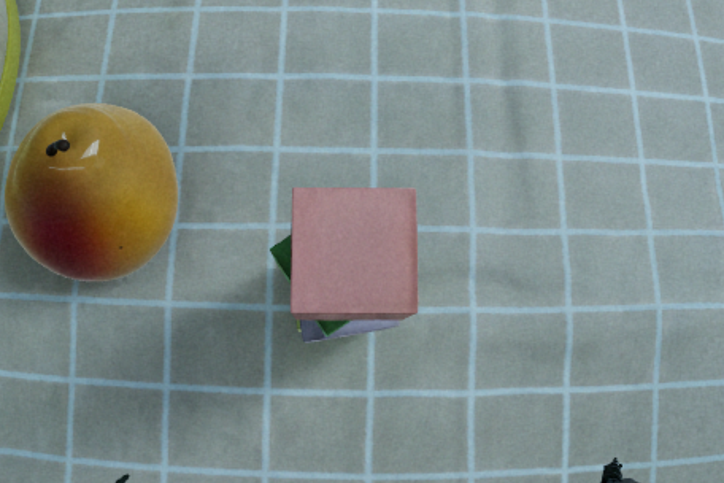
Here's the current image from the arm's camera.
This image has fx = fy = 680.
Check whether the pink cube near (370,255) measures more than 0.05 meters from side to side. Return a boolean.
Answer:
False
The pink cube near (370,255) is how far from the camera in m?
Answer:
Roughly 0.179 meters
